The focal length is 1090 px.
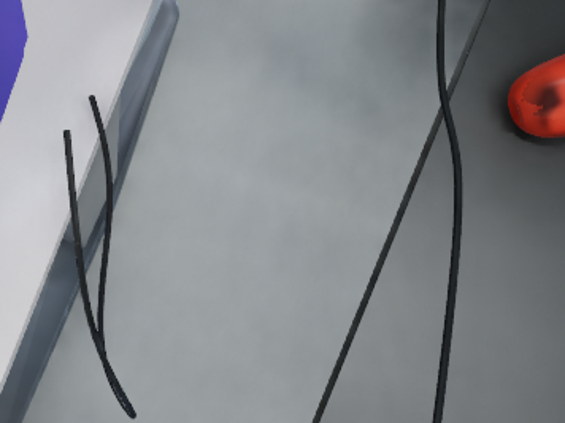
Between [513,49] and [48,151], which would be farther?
[513,49]

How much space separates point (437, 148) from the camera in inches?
21.56

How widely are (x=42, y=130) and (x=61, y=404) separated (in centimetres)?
84.5

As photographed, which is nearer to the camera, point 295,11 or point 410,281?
point 410,281

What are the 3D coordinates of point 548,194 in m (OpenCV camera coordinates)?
(0.134, -0.009, 0.555)

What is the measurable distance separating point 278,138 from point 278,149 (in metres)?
0.013

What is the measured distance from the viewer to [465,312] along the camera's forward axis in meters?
0.544

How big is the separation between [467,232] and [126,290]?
73.0cm

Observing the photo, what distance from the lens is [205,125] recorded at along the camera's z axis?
4.098 feet

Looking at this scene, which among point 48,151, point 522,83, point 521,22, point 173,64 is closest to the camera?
point 48,151

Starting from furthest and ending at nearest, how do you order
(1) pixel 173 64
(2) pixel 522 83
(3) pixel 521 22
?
(1) pixel 173 64
(3) pixel 521 22
(2) pixel 522 83

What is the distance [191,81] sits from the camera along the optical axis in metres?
1.250

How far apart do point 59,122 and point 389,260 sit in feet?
0.651

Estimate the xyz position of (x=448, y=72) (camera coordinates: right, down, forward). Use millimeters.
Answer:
(198, -167, 1299)

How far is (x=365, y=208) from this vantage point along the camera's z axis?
4.171ft

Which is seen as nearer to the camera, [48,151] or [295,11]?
[48,151]

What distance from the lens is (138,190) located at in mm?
1232

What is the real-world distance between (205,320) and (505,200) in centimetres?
72.2

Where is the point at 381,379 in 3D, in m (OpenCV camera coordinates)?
(0.048, 0.081, 0.536)

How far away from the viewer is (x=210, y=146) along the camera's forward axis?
1248 mm

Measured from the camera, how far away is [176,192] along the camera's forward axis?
4.063 feet

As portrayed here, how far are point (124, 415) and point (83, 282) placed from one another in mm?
854

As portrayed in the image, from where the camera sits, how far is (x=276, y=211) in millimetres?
1255
